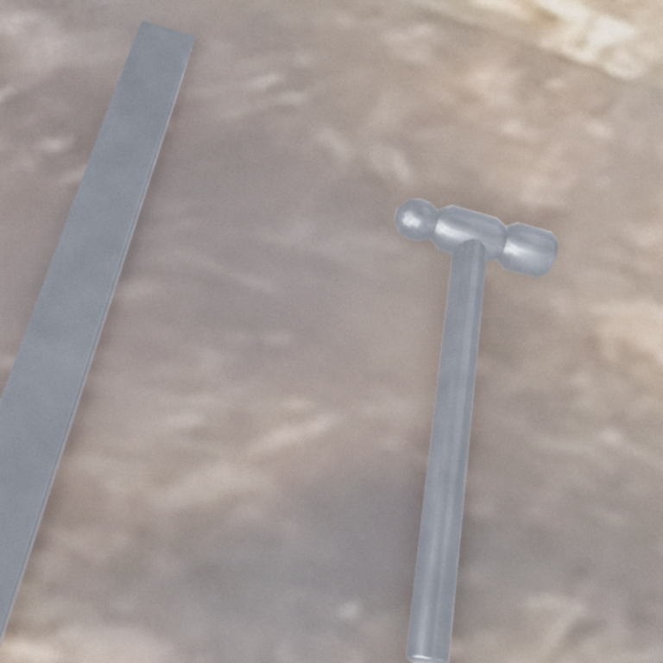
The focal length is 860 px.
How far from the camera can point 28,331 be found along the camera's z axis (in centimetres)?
28.7

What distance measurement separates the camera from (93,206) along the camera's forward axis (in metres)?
0.313

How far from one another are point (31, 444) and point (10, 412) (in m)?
0.013

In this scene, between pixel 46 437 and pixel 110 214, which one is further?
pixel 110 214

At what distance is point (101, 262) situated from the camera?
304mm

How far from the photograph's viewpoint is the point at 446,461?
0.297 metres

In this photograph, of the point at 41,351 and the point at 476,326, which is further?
the point at 476,326

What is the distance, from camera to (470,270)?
1.089ft

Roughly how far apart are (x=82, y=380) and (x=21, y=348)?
0.023 meters

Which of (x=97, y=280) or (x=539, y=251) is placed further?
(x=539, y=251)

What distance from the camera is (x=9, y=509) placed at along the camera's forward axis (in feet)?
0.856

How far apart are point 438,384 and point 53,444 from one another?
0.445ft

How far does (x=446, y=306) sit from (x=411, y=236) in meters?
0.033

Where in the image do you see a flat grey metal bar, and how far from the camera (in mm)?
[124,145], 327 mm

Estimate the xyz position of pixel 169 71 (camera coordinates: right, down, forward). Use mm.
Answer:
(-66, -106, 349)

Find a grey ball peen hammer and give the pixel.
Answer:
(465, 228)

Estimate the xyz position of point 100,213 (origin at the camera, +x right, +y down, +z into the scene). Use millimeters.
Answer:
(-84, -43, 312)

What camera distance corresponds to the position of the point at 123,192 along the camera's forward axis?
0.319 m

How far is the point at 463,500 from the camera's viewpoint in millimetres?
295
